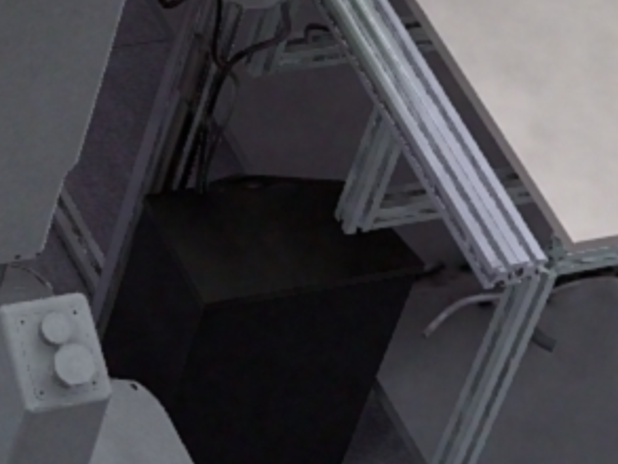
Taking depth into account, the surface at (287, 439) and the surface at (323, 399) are 0.07 m apart.
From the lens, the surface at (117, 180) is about 4.44 m away.
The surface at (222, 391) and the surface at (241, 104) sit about 0.55 m from each other.
